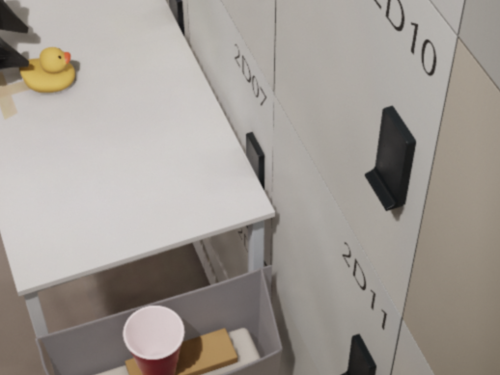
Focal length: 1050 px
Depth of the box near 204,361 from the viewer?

5.6 feet.

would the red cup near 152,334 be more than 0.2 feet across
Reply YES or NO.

YES.

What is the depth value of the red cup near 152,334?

5.5 feet.

